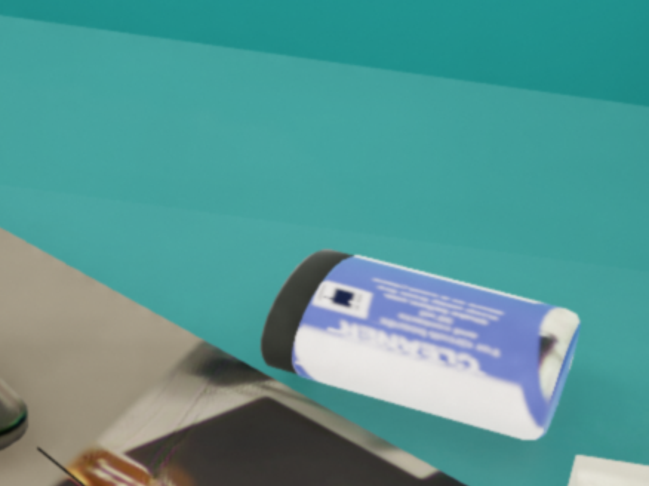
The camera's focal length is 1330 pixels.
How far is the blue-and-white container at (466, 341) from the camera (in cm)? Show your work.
Physical size ≈ 5.0 cm
Edge pixels: (306, 307), (565, 380)
Size in pixels = √((565 − 306)² + (380 − 307)²) = 269 px
Distance from the camera = focal length × physical size / size in pixels = 1330 × 5.0 / 269 = 24.7 cm
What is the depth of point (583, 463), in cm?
23.5
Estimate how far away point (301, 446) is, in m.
0.234
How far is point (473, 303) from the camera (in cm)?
25.8
